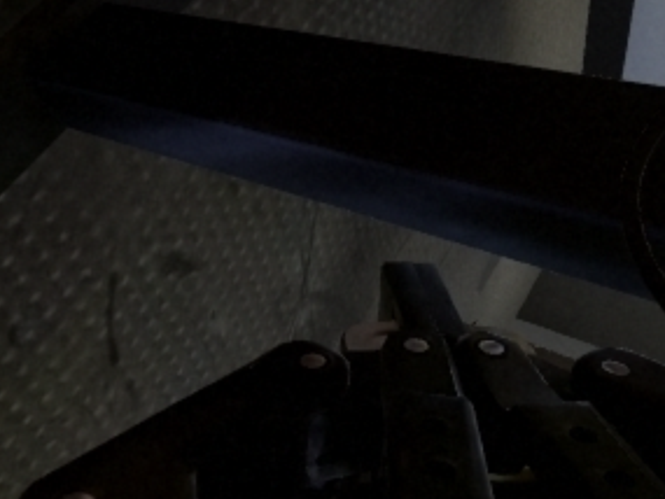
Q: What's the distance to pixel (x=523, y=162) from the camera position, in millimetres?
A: Around 327 millimetres.
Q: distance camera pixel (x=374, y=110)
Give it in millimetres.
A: Maybe 367 millimetres.
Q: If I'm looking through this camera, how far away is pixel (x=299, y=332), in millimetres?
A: It's about 1096 millimetres away.
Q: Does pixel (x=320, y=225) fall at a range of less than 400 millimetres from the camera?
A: no
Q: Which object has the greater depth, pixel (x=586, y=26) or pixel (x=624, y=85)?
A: Pixel (x=586, y=26) is deeper.
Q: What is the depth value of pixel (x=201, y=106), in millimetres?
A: Its depth is about 398 millimetres.
